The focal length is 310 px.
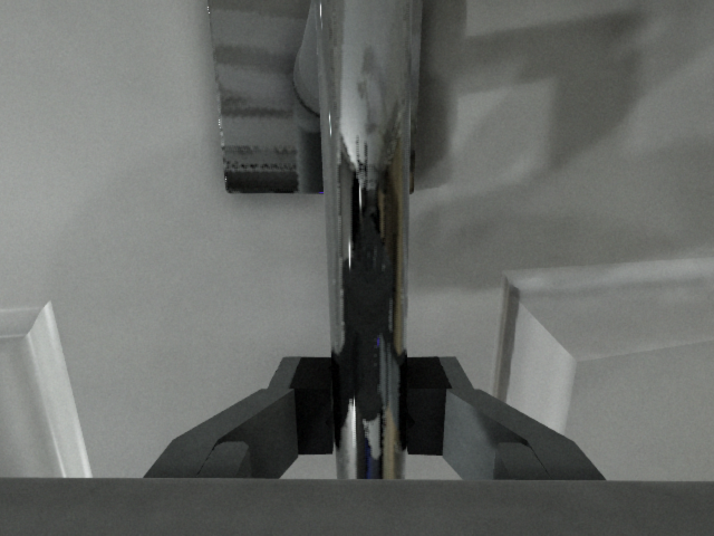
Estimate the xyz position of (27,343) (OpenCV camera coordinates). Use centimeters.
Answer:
(-11.8, 2.7, 11.5)

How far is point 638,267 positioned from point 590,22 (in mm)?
121

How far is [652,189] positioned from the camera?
0.156 meters

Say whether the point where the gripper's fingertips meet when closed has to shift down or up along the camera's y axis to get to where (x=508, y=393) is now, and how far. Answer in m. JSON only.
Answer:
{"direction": "down", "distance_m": 0.039}

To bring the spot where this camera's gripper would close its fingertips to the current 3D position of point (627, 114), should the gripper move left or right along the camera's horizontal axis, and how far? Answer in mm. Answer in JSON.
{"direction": "right", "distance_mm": 121}

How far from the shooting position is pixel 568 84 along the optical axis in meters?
0.132

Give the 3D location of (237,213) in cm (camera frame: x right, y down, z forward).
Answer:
(-4.3, -1.9, 11.3)

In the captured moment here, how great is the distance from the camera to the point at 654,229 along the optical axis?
6.41 inches

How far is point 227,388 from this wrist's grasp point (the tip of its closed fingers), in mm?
68

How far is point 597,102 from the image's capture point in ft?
0.451

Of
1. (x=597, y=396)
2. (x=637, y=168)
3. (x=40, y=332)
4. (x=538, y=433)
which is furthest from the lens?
(x=597, y=396)

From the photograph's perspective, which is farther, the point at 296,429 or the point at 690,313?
the point at 690,313

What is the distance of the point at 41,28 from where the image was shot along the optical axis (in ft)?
0.294

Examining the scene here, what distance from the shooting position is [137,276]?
10.9 cm

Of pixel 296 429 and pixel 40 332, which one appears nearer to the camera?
pixel 296 429

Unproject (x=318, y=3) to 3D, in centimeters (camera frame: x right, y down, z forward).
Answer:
(-0.7, -4.6, 5.5)

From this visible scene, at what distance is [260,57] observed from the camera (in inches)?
3.73

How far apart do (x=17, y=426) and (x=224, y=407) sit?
0.241 feet

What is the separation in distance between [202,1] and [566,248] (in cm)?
17.4

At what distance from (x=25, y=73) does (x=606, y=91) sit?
21.1 centimetres

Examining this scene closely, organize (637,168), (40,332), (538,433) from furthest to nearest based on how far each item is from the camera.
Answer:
(637,168) > (40,332) > (538,433)

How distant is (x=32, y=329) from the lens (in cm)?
11.3

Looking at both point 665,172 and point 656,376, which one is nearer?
point 665,172

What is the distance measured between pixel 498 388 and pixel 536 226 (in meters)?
0.090

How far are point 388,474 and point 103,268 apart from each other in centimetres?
10.9

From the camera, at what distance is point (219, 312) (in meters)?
0.119

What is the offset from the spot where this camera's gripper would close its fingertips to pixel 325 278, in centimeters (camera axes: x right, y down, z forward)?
(-1.6, -2.7, 3.5)
